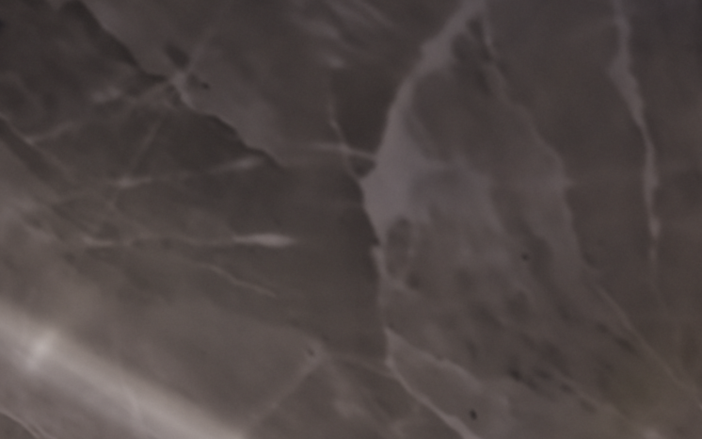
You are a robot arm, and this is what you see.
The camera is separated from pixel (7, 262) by 8 inches.
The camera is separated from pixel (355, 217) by 7 inches.
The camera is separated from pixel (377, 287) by 8 inches.
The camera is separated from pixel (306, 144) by 7 inches.
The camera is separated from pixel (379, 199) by 7 inches.
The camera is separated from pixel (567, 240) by 7 inches.
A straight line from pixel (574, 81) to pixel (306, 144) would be 2 inches long.
